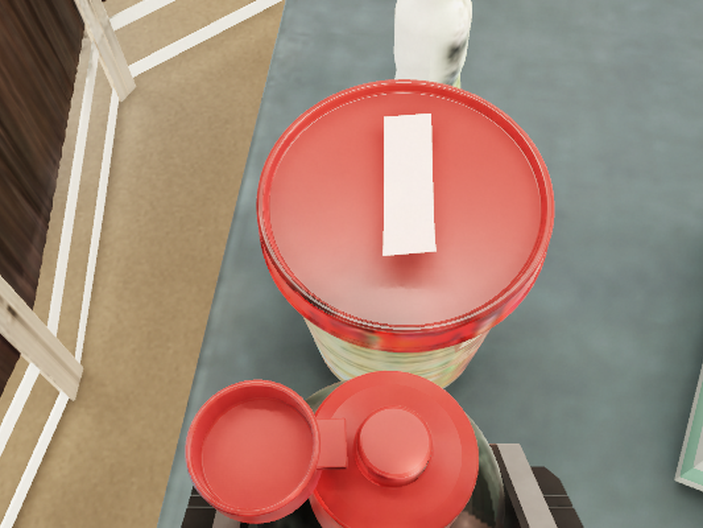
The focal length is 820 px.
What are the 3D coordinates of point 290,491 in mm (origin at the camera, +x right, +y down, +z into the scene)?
(-10, 37, 132)

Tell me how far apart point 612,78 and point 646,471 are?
0.24 meters

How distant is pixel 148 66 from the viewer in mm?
1423

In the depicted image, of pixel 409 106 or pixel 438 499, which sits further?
pixel 409 106

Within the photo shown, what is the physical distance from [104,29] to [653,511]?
45.51 inches

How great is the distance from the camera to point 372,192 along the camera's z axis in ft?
1.06

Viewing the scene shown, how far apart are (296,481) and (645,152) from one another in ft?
1.31

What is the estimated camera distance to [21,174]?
3.320 ft

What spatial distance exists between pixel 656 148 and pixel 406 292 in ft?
0.80

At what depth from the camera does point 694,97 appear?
492 mm

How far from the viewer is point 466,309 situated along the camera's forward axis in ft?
0.99

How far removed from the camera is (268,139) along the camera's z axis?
486mm

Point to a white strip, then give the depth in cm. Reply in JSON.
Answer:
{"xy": [413, 161], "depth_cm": 32.3}

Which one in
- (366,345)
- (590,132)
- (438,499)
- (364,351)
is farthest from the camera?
(590,132)

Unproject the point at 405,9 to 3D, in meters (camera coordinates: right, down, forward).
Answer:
(0.026, -0.124, 0.403)

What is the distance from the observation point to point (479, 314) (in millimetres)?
295

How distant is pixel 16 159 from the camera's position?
99.7cm

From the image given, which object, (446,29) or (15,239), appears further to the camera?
(15,239)
